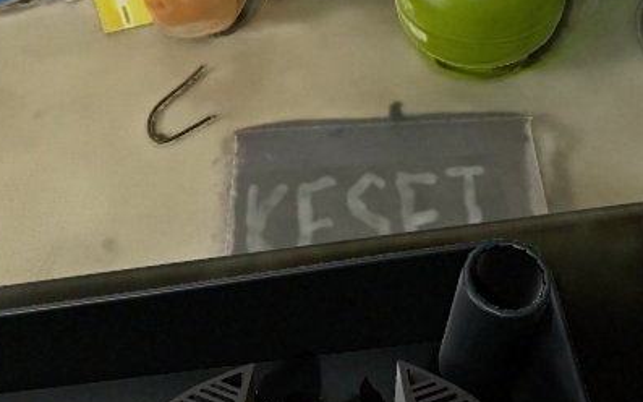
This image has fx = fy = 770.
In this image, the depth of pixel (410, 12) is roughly 113 cm.
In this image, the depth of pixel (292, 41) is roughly 129 cm.
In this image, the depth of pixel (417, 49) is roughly 126 cm.
